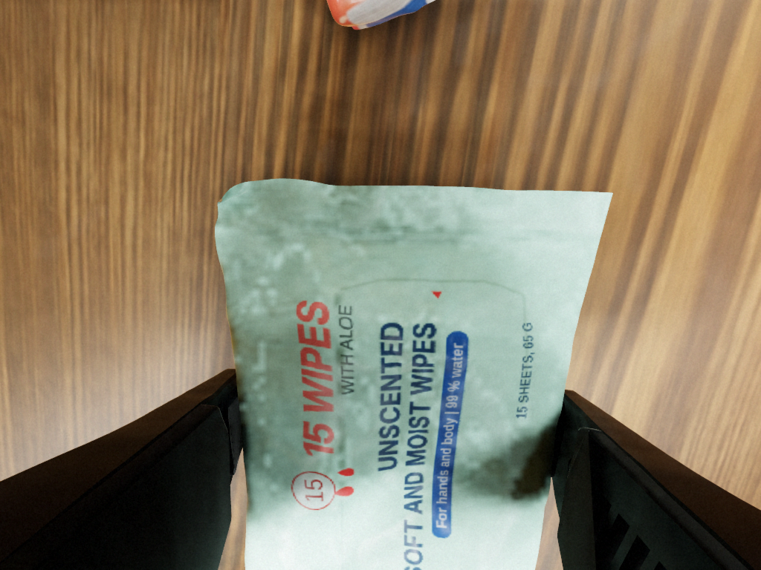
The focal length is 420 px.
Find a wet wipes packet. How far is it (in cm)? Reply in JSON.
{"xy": [359, 338], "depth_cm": 7.7}
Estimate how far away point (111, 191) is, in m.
0.108
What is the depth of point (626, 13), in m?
0.107
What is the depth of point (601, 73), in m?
0.110
